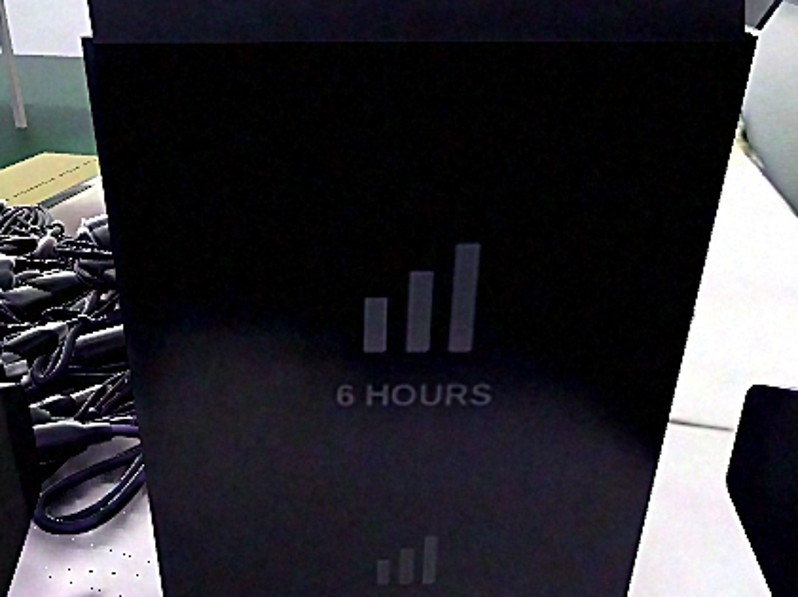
Prompt: Is the fingertip distance to pixel (54, 512) shorter than 10 in?
Response: Yes.

